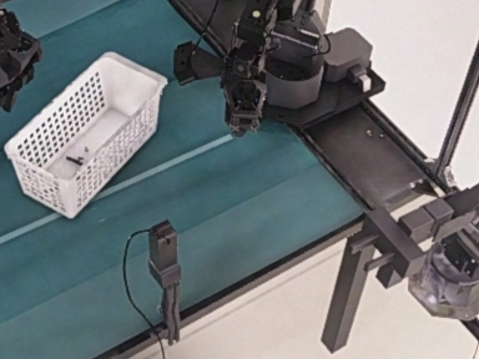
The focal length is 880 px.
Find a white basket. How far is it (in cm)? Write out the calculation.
Location: (140, 87)
Edges: (27, 194), (146, 68)
Size in pixels = √((146 - 27)² + (194 - 68)²) = 173 px
Physical size ≈ 31.5 cm
Depth = focal length · physical size / size in pixels = 880 · 31.5 / 173 = 160.2 cm
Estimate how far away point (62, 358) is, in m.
1.38
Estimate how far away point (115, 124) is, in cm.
169.3
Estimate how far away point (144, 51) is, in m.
1.83
